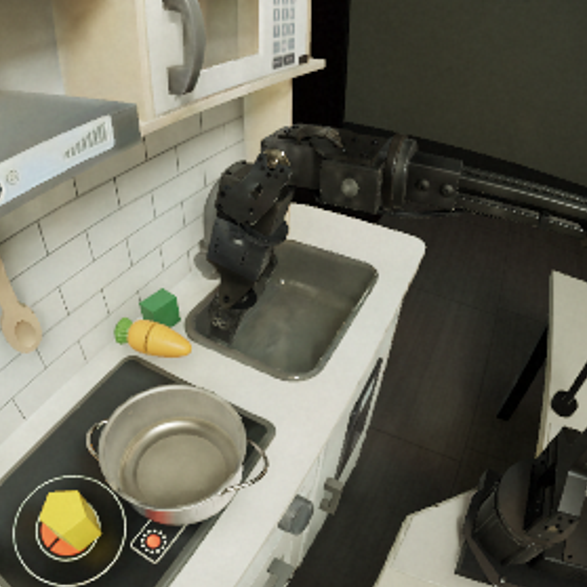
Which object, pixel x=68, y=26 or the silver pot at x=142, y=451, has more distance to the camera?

silver pot at x=142, y=451

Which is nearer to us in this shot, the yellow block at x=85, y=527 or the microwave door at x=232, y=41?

yellow block

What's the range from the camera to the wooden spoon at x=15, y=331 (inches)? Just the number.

13.2

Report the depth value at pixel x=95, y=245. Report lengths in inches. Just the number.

16.6

